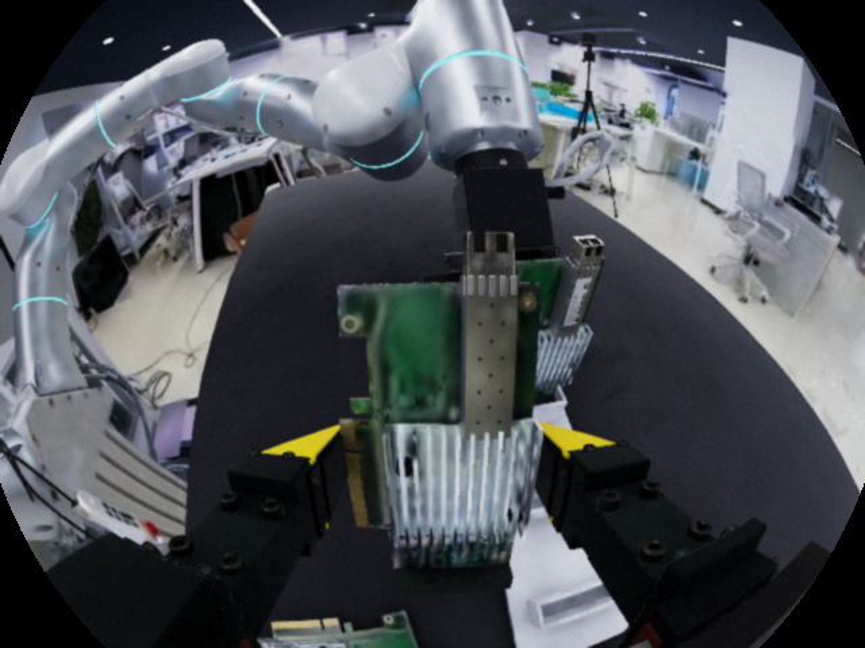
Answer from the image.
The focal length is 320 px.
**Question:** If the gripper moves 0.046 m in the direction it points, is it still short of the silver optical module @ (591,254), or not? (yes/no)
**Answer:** No

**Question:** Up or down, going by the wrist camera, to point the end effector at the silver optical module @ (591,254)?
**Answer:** Up

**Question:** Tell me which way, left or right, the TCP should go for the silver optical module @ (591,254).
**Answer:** Right

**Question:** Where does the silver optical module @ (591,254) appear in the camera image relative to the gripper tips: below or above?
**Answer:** Above

